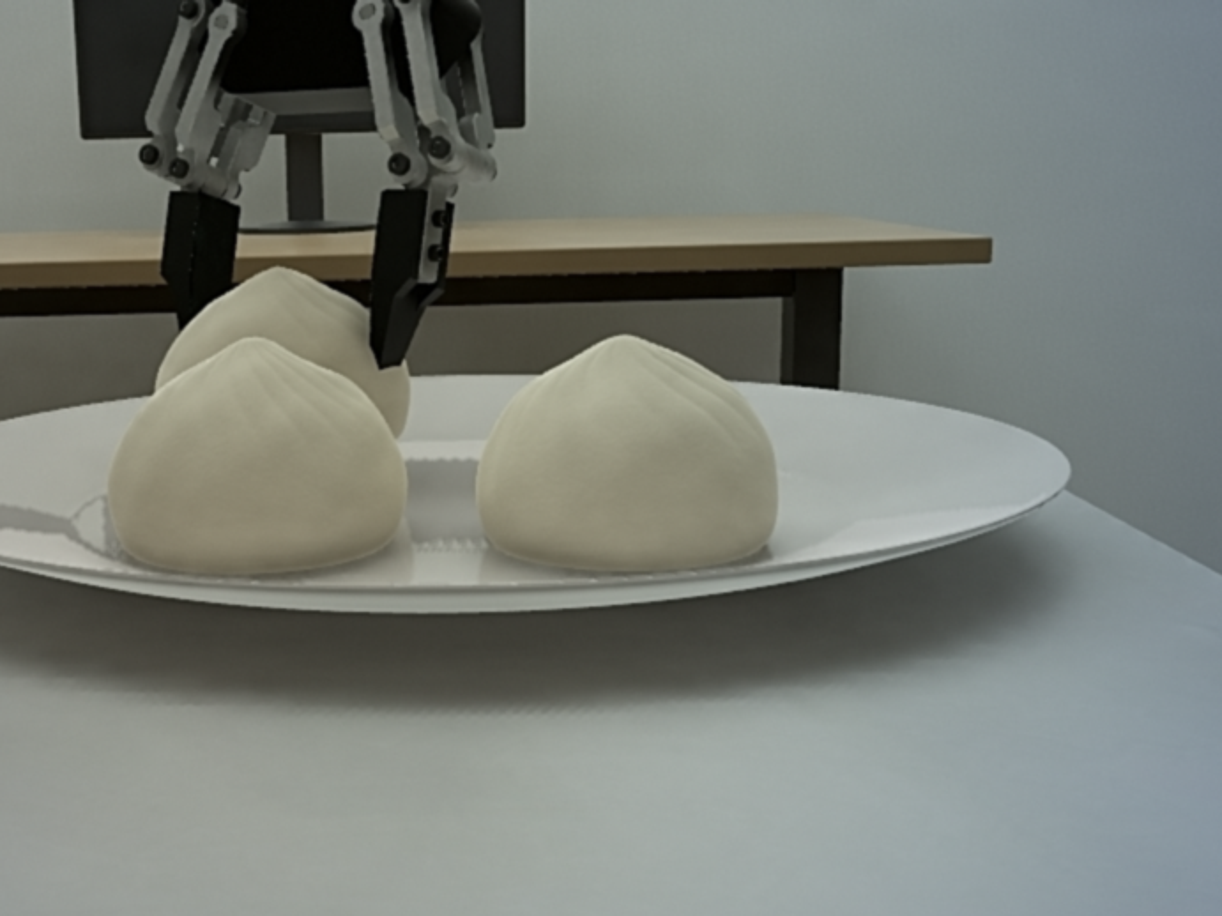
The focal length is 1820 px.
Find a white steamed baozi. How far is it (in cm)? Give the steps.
Location: (635, 464)
Edge pixels: (481, 453), (774, 453)
Apparent size = 774 − 481 = 293 px
True size ≈ 7.0 cm
Distance = focal length × true size / apparent size = 1820 × 7.0 / 293 = 43.5 cm
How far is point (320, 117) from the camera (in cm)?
244.3
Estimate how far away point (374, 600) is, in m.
0.358
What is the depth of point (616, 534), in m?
0.416
